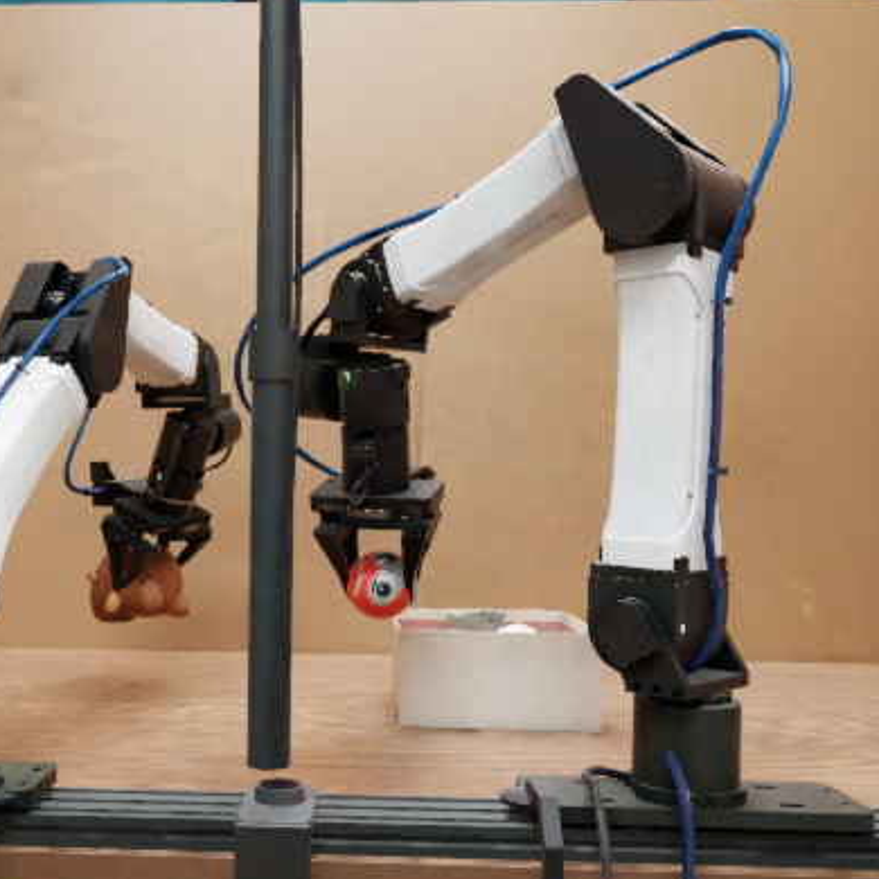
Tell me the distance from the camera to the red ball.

The red ball appears at a camera distance of 0.847 metres.

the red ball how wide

The red ball is roughly 0.049 metres across.

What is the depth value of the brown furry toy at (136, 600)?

The brown furry toy at (136, 600) appears at a camera distance of 1.111 metres.

